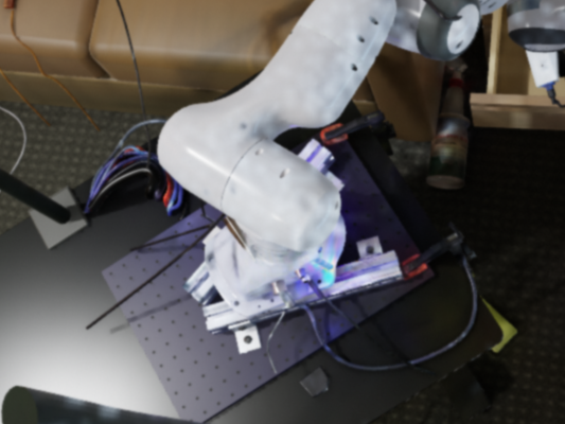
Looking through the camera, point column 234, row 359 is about 1.7 m away.
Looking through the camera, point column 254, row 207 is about 1.3 m away.
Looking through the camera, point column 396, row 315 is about 1.7 m away.
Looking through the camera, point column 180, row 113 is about 1.4 m away.
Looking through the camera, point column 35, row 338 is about 1.8 m away.
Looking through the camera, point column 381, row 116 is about 1.8 m away.
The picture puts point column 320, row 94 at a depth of 1.4 m.
